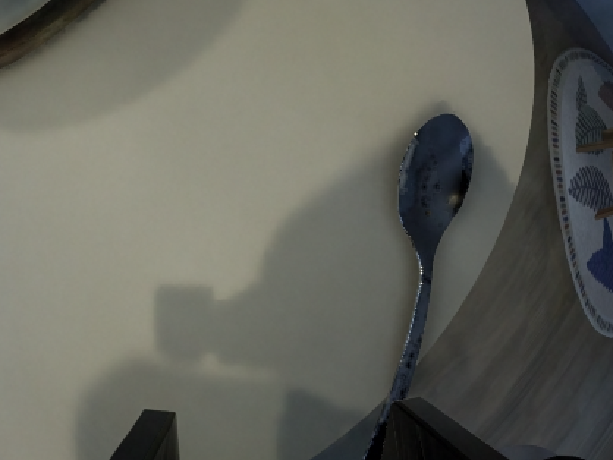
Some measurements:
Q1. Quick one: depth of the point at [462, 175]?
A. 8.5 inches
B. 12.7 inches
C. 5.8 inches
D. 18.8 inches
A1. C.

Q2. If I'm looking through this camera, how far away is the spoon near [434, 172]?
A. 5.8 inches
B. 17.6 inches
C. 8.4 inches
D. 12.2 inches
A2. A.

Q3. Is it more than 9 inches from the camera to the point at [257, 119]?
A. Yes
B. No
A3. B.

